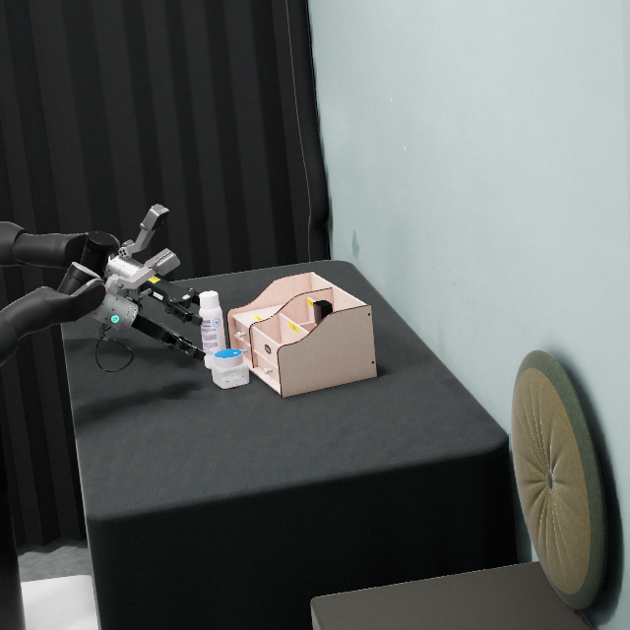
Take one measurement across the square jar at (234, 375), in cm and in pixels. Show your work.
Physical size ≈ 6.9 cm
Opposite edges: (212, 376), (248, 375)
Size in pixels = √((248 − 212)² + (376 − 375)²) = 36 px
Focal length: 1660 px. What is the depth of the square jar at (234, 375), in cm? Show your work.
Distance = focal length × physical size ÷ size in pixels = 1660 × 6.9 ÷ 36 = 318.2 cm
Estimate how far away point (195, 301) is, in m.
3.225
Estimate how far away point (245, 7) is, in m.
3.905
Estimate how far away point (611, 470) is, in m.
2.325
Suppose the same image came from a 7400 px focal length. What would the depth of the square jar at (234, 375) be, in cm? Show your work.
Distance = focal length × physical size ÷ size in pixels = 7400 × 6.9 ÷ 36 = 1418.3 cm
